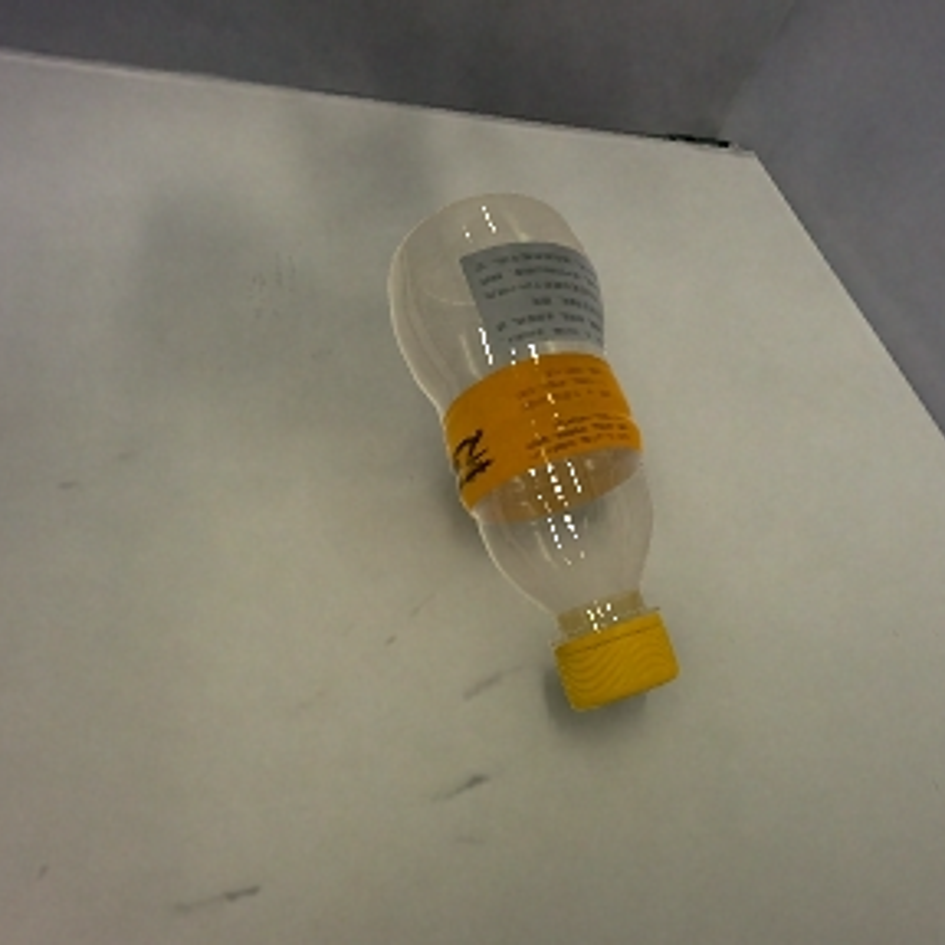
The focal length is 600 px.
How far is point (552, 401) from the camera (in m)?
0.158
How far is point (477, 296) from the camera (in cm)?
16.5
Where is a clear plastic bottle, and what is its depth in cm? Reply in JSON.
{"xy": [520, 264], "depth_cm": 16.7}
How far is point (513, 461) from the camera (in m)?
0.156
